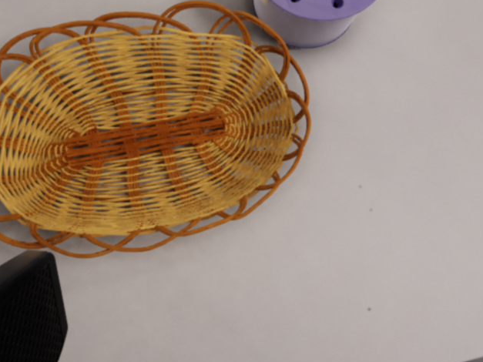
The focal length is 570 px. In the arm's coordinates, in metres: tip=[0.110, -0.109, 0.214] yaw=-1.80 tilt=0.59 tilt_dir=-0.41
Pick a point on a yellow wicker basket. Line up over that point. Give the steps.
Yellow wicker basket: at (82, 227)
Spot straight below the gripper: (240, 267)
Error right in the image ≈ -0.082 m
Error up in the image ≈ 0.022 m
Image right, in the arm's axes = (cos(yaw), sin(yaw)) = (cos(-1.80), sin(-1.80)) = (-0.227, -0.974)
Image up, in the arm's axes = (-sin(yaw), cos(yaw)) = (0.974, -0.227)
Move = error right × image right + error up × image up = -0.082 × (-0.227, -0.974) + 0.022 × (0.974, -0.227) = (0.040, 0.075) m
Goal = tip + move = (0.110, -0.109) + (0.040, 0.075) = (0.150, -0.034) m
Distance to move = √(0.040² + 0.075²) = 0.085 m
Lined up before moving (within 0.02 m)? 0.085 ≥ 0.02, so no
